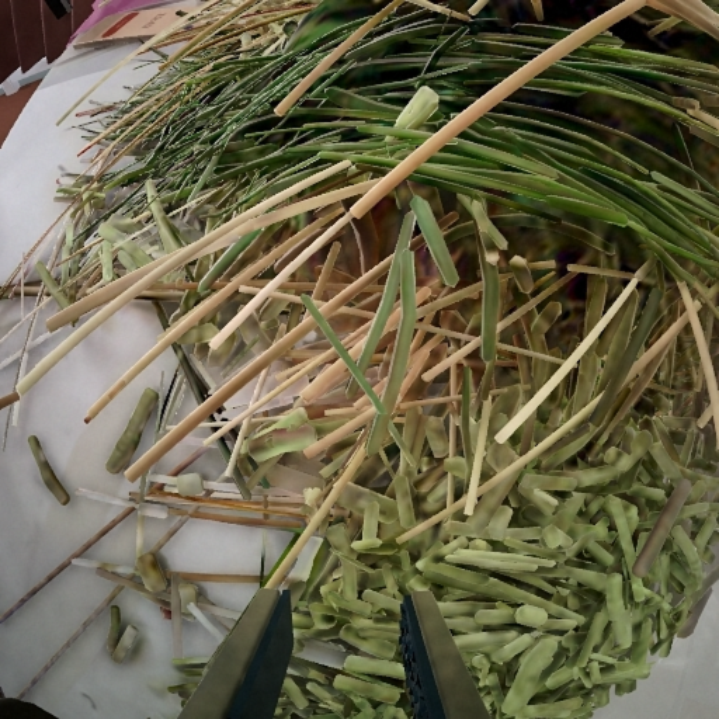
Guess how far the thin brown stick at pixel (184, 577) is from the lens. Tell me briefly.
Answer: It's roughly 5.7 inches from the lens.
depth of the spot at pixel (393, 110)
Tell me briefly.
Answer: Roughly 4.6 inches from the viewpoint.
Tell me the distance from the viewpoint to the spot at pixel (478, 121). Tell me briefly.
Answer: Maybe 4.1 inches.
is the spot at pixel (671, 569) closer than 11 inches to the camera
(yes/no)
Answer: yes
